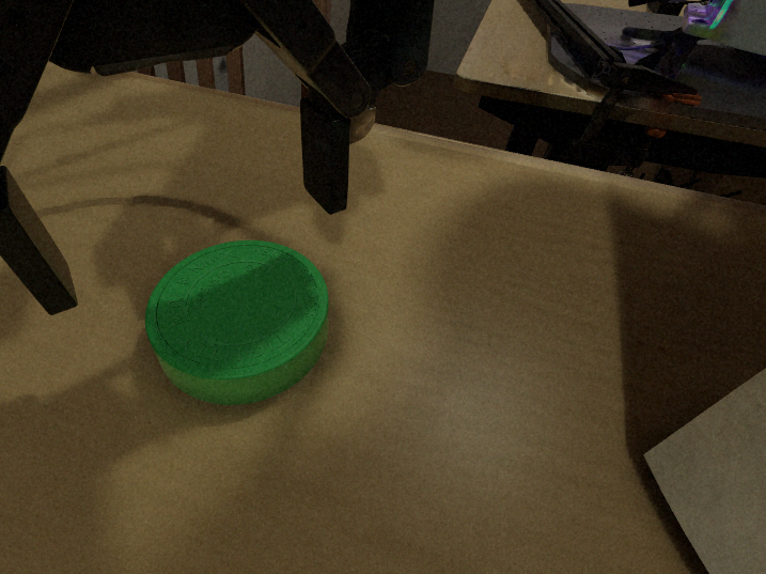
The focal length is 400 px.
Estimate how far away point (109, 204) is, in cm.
22.5
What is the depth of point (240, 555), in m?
0.114
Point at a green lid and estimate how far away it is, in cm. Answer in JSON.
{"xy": [219, 311], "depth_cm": 15.2}
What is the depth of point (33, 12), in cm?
6.8
